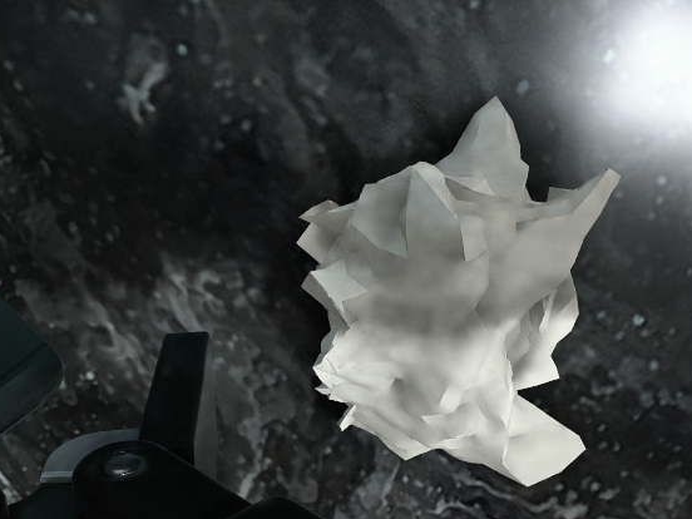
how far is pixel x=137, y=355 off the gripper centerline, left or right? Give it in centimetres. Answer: Close to 6.3 centimetres left.
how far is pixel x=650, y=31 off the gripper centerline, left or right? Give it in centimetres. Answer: Close to 4.4 centimetres right.
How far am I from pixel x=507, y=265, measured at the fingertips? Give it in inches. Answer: It's 0.6 inches.
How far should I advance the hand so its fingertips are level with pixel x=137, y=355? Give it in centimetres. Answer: About 4.2 centimetres.
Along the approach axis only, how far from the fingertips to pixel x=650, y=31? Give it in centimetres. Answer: 4.1 centimetres forward.
